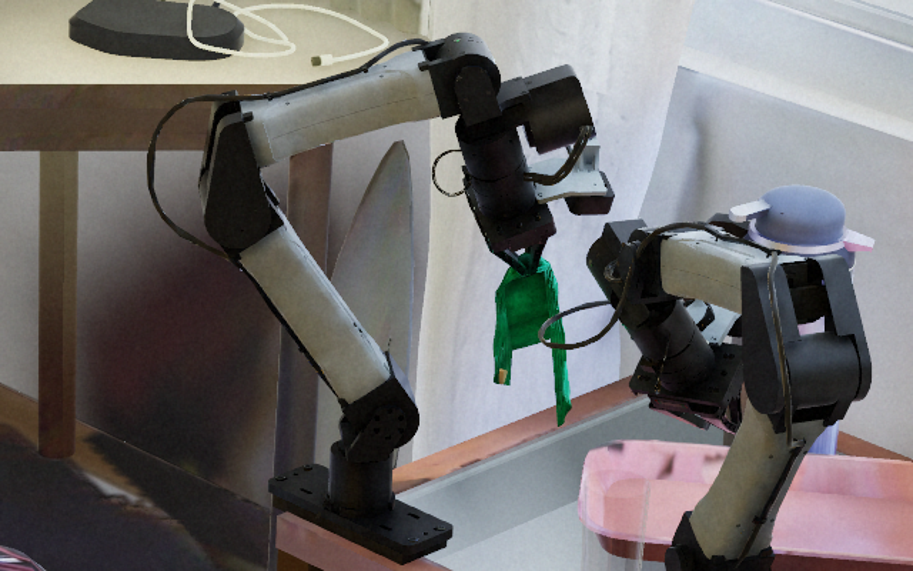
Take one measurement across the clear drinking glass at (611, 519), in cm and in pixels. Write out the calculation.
Actual span ~ 5.9 cm
Opposite edges: (582, 519), (646, 521)
Span in pixels = sqrt((646 - 582)**2 + (521 - 519)**2) = 64 px
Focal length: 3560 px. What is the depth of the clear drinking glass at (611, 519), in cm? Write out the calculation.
Depth = focal length * actual span / span in pixels = 3560 * 5.9 / 64 = 328.2 cm
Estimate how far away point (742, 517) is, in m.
3.11
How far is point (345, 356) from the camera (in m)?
3.42
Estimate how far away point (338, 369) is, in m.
3.42
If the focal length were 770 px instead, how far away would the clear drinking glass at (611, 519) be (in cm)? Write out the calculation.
Depth = focal length * actual span / span in pixels = 770 * 5.9 / 64 = 71.0 cm
